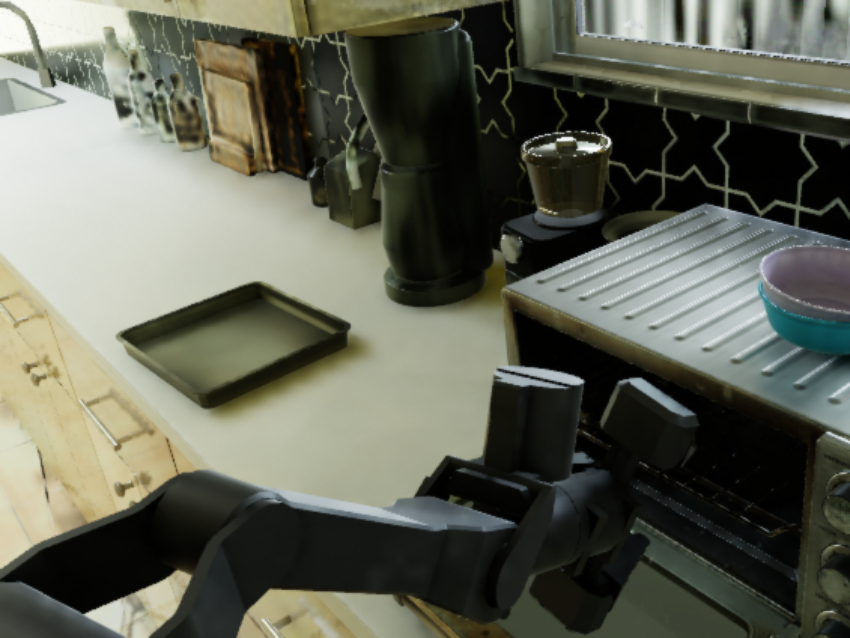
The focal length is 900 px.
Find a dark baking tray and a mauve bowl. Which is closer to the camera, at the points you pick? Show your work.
Dark baking tray: pixel (239, 328), depth ≈ 139.4 cm
Mauve bowl: pixel (829, 288), depth ≈ 75.0 cm
Compare the depths: 75.0 < 139.4
Closer: mauve bowl
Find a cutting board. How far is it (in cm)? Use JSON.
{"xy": [247, 69], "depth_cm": 205.1}
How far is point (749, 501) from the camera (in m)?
0.832
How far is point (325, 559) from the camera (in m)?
0.382
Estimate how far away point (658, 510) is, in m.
0.821
